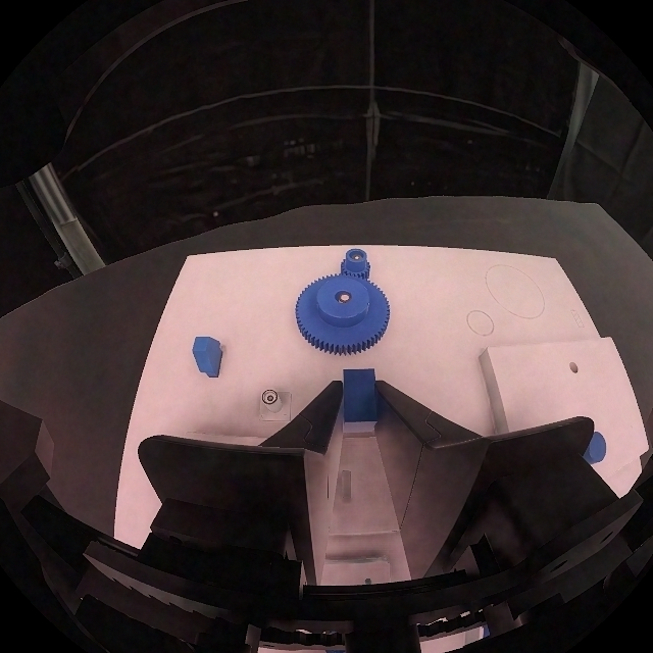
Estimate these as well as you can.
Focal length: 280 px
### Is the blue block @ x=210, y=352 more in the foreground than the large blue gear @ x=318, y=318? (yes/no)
Yes.

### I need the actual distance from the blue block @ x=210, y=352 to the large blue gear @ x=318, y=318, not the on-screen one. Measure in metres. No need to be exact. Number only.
0.07

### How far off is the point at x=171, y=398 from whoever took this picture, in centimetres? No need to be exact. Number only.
16

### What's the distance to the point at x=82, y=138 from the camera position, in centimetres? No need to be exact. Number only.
32

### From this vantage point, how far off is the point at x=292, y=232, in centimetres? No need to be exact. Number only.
25

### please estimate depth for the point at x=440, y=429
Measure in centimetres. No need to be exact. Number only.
6

